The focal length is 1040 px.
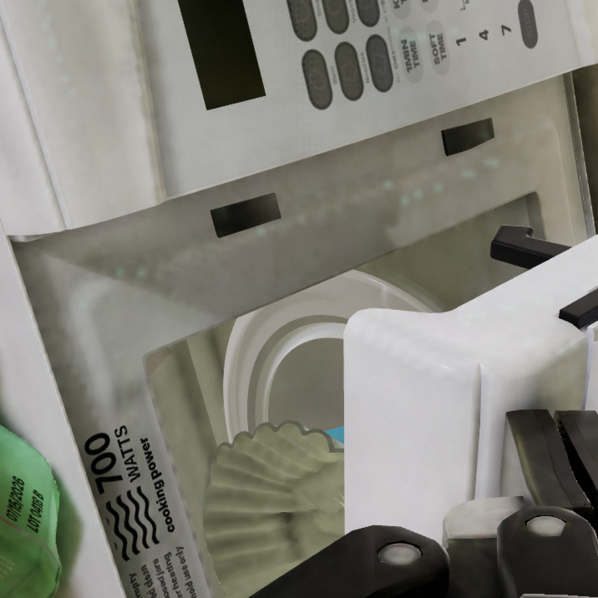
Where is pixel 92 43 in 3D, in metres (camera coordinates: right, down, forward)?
(-0.047, -0.058, 0.245)

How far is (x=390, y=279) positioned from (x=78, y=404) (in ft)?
0.746

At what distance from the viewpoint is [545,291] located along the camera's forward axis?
186 mm

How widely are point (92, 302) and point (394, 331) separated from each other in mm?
131

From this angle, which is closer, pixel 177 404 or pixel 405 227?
pixel 405 227

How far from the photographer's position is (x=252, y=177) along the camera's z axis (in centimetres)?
31.5

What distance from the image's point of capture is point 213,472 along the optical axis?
1.623 feet

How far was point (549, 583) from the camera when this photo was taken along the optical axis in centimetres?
11.0

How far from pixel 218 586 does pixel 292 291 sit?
354 mm

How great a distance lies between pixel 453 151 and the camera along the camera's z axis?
0.369m

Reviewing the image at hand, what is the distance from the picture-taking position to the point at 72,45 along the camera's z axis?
0.242 metres

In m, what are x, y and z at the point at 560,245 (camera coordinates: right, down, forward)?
(0.060, -0.012, 0.237)

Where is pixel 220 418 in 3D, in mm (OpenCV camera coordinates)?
(-46, 70, 620)

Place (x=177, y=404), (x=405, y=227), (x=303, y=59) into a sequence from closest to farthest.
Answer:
(x=303, y=59)
(x=405, y=227)
(x=177, y=404)

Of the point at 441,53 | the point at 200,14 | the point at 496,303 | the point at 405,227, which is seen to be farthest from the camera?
the point at 405,227

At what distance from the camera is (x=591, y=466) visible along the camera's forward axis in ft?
0.471

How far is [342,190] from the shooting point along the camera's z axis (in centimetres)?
33.7

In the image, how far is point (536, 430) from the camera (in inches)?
6.12

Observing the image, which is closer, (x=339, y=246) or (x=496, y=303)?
(x=496, y=303)

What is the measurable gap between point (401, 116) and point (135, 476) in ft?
0.424

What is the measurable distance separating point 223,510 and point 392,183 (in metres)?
0.218

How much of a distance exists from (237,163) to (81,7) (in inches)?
2.16
